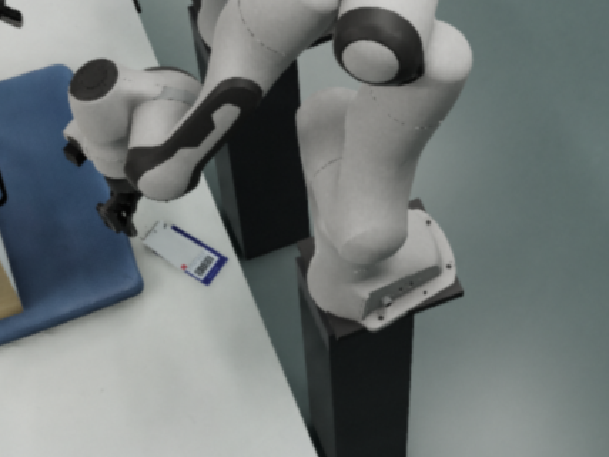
Find the distance between the product tag at column 186, row 262 and the camera.
=> 2.58 m
what is distance of pixel column 67, row 360 to the camera
=> 2.52 m
How far into the scene is pixel column 398, row 3, counting from the camera?
=> 1.92 m
Say the depth of pixel column 568, row 212.
=> 3.41 m
What's the camera depth reading for pixel column 321, row 354?
=> 2.69 m
What's the camera's distance to pixel column 300, row 280?
=> 2.62 m
Depth estimate for pixel column 274, row 382, please.
=> 2.49 m
